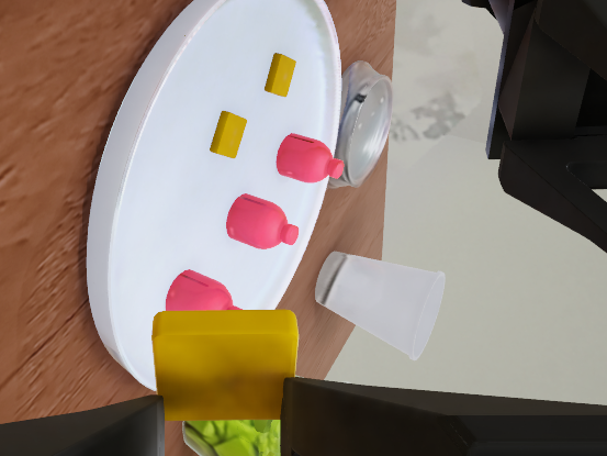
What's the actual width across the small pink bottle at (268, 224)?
2.7 cm

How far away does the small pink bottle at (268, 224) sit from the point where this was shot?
38.3 cm

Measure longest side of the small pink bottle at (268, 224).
4.2 cm

